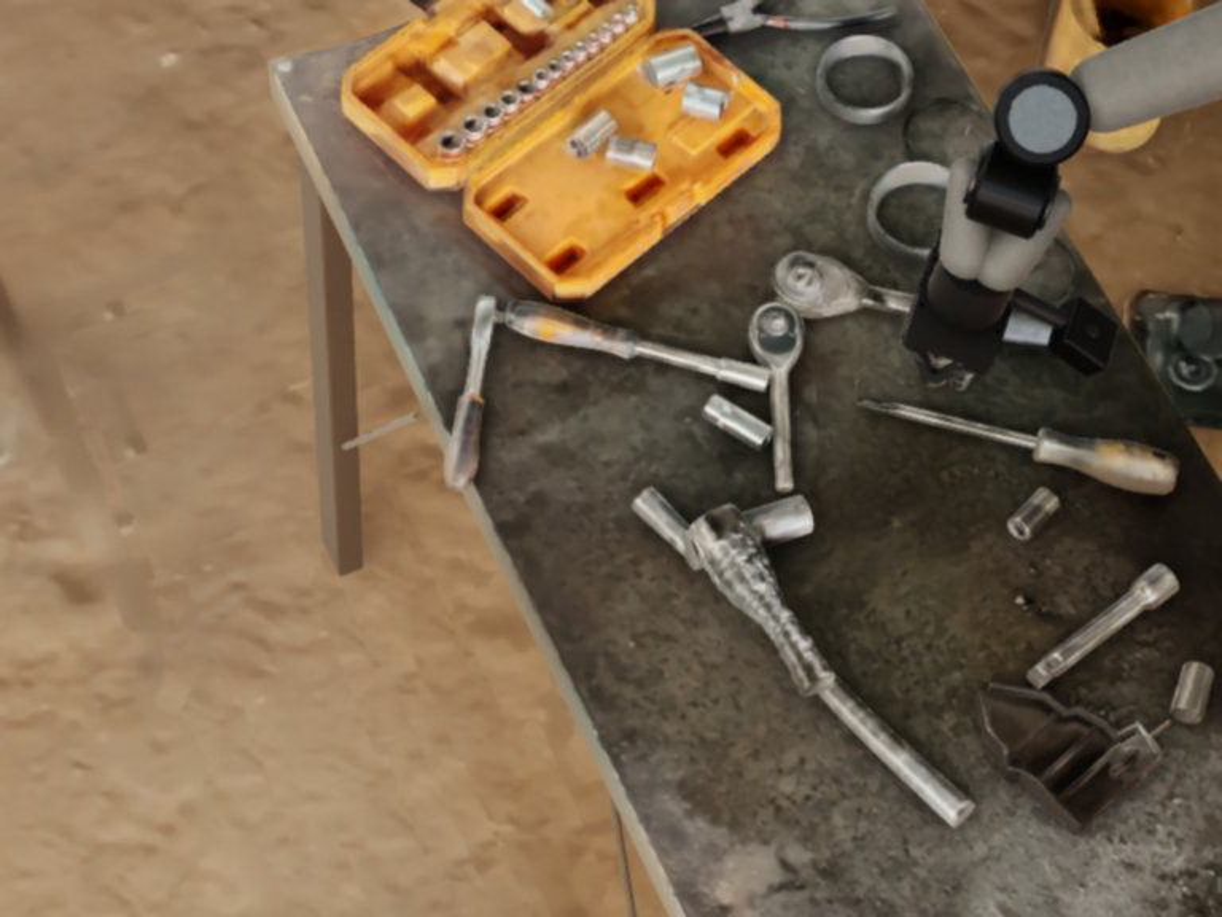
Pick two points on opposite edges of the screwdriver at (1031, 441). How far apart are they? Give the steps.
Physical size ≈ 23.8 cm
Edge pixels: (858, 398), (1176, 477)
Size in the image = √((1176 − 858)² + (477 − 398)²) = 328 px
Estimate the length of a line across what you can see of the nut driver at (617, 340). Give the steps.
Physical size ≈ 20.1 cm
Edge pixels: (504, 312), (768, 378)
Size in the image = √((768 − 504)² + (378 − 312)²) = 272 px
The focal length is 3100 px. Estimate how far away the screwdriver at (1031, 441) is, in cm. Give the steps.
Depth = focal length × physical size / size in the image = 3100 × 23.8 / 328 = 224.9 cm
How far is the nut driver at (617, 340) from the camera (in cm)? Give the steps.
Depth = focal length × physical size / size in the image = 3100 × 20.1 / 272 = 229.1 cm
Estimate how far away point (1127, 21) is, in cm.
329.0
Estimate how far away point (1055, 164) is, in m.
2.072
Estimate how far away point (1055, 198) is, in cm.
211.6
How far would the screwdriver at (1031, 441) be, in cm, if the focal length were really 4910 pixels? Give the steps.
Depth = focal length × physical size / size in the image = 4910 × 23.8 / 328 = 356.3 cm
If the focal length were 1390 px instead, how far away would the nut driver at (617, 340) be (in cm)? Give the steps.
Depth = focal length × physical size / size in the image = 1390 × 20.1 / 272 = 102.7 cm
